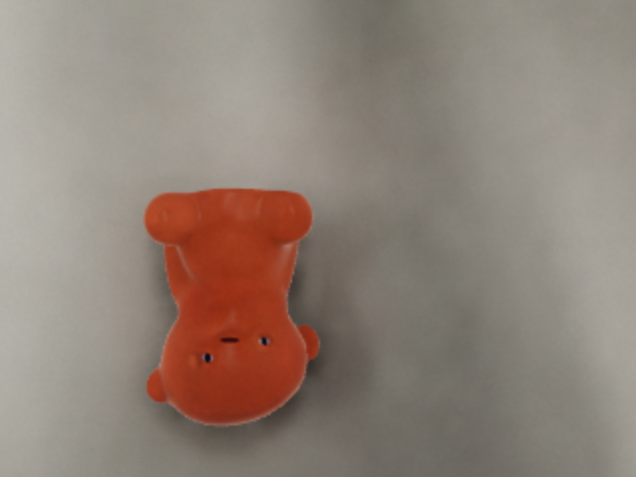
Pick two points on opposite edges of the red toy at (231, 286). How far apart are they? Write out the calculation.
Real size ≈ 7.9 cm
Endpoints: (229, 189), (234, 425)
Size in pixels = sqrt((234 - 229)^2 + (425 - 189)^2) = 236 px
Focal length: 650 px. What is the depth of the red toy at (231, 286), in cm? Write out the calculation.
Distance from the camera = focal length * real size / size in pixels = 650 * 7.9 / 236 = 21.8 cm
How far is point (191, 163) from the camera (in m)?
0.27
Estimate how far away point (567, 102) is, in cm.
28.0
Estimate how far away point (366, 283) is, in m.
0.26
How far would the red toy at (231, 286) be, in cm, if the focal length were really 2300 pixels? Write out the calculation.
Distance from the camera = focal length * real size / size in pixels = 2300 * 7.9 / 236 = 77.0 cm
